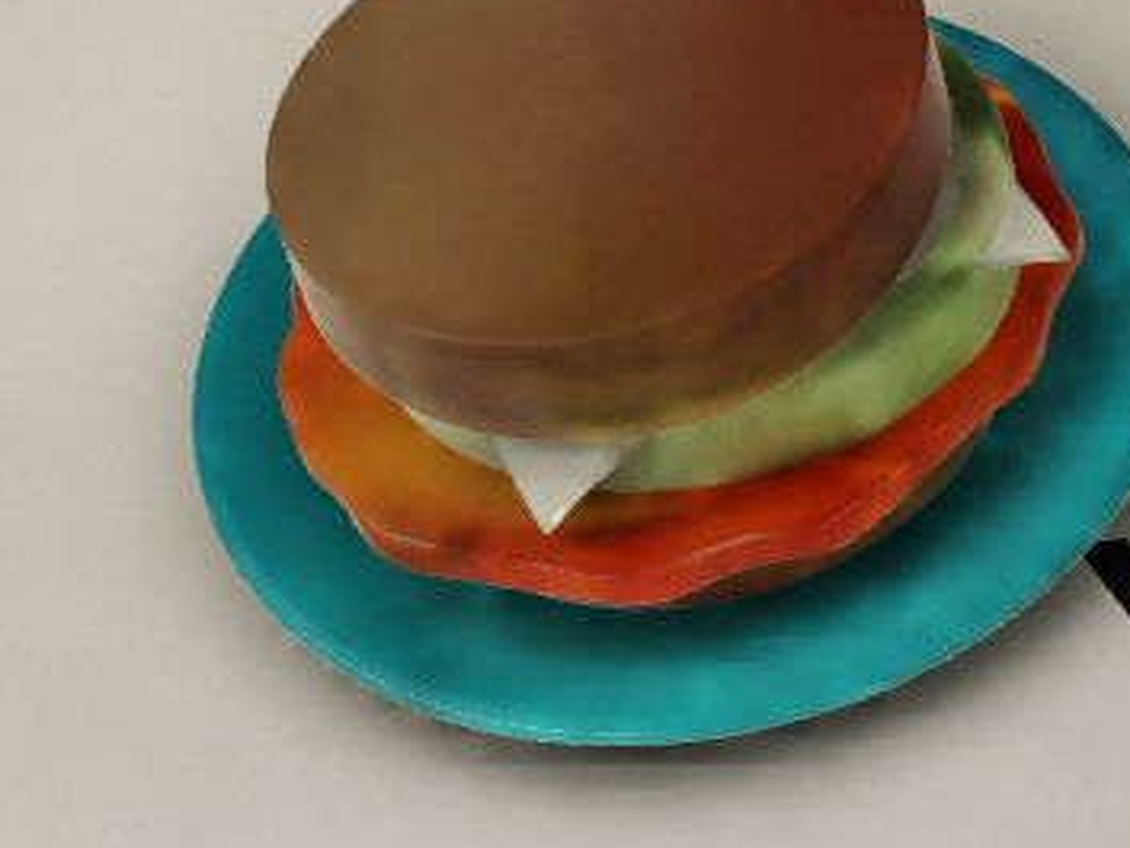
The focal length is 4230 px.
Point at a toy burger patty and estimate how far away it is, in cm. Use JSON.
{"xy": [465, 152], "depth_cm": 41.5}
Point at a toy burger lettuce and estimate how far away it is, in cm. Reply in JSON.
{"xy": [843, 411], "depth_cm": 40.2}
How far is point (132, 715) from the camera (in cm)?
43.7
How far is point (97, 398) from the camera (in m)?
0.47
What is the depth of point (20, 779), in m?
0.44
